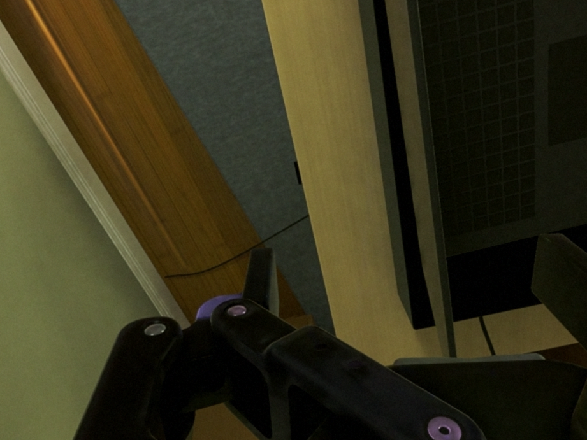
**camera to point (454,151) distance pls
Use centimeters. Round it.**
53

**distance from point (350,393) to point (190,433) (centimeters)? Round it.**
166

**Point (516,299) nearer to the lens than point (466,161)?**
no

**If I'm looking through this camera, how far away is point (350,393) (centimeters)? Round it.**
8

